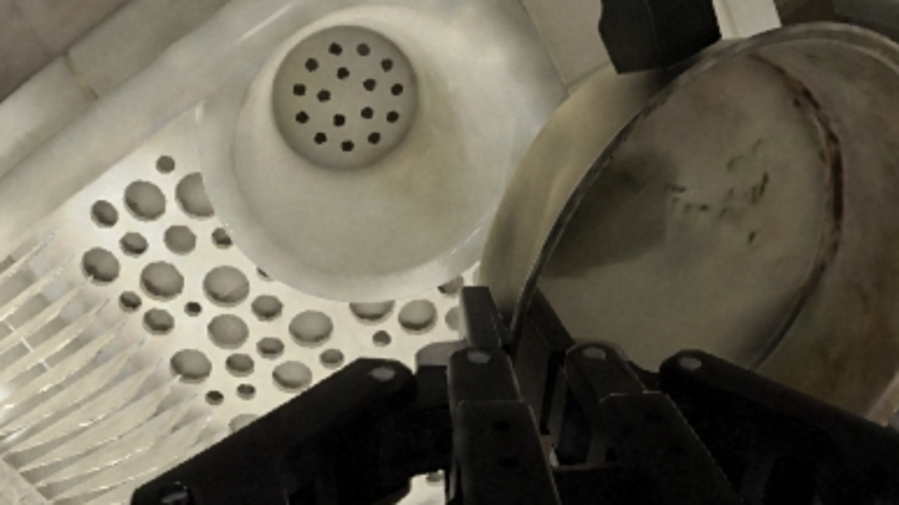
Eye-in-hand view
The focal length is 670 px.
1. how far from the white dish rack at pixel <441, 210> are the gripper tips right now
A rough figure will do.
About 10 centimetres straight-line.
